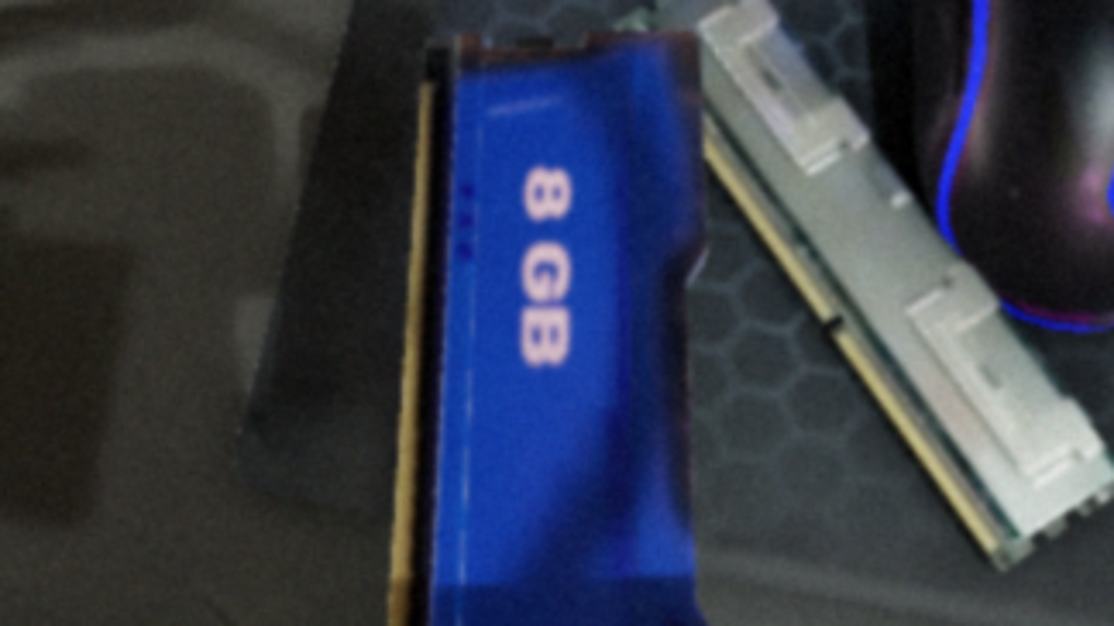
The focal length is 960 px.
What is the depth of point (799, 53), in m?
0.20
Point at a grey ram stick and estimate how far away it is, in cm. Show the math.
Pixel: (954, 366)
Endpoints: (808, 300), (928, 214)
Size in pixels = √((928 - 808)² + (300 - 214)²) = 148 px
Physical size ≈ 3.0 cm
Distance from the camera = focal length × physical size / size in pixels = 960 × 3.0 / 148 = 19.5 cm
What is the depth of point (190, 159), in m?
0.21
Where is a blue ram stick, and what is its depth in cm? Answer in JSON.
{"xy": [551, 166], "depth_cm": 10.9}
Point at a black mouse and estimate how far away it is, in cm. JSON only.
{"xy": [1029, 98], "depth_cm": 17.4}
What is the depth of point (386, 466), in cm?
18.7
